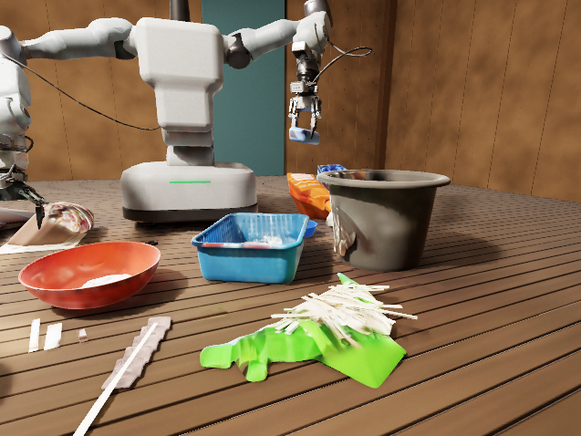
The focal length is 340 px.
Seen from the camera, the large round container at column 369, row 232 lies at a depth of 39.3 inches.
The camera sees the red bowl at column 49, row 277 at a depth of 34.6 inches.
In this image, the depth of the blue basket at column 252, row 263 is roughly 36.2 inches.
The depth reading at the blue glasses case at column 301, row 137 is 37.8 inches.
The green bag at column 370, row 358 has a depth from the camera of 23.3 inches.
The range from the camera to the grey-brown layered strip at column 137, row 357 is 24.4 inches.
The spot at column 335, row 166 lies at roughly 64.2 inches from the camera.
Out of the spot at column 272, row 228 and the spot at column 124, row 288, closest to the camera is the spot at column 124, row 288.
